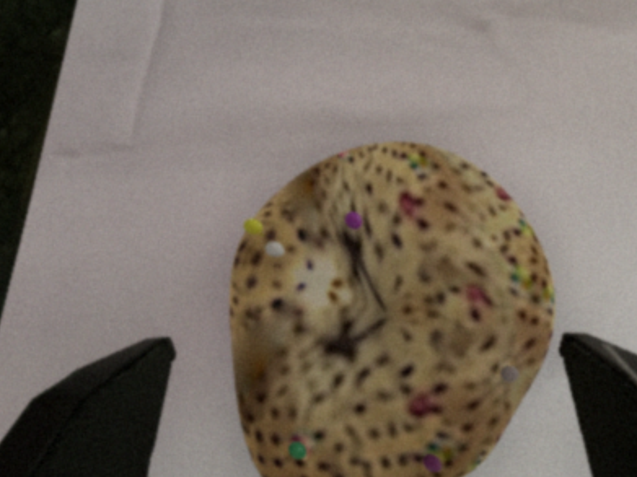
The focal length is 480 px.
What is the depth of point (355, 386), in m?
0.103
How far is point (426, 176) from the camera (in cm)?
11.1
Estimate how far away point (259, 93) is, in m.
0.152
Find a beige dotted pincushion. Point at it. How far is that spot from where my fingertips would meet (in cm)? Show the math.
Where the fingertips would meet: pixel (369, 347), depth ~ 10.3 cm
Beige dotted pincushion: pixel (333, 331), depth ~ 10.6 cm
Ahead = object depth - fingertip depth = 10.6 - 10.3 = 0.3 cm
Right of the fingertips ~ -0.8 cm
Down from the fingertips ~ -0.3 cm
Distance = sqrt(ahead**2 + right**2 + down**2) = sqrt(0.3**2 + (-0.8)**2 + (-0.3)**2) = 0.9 cm
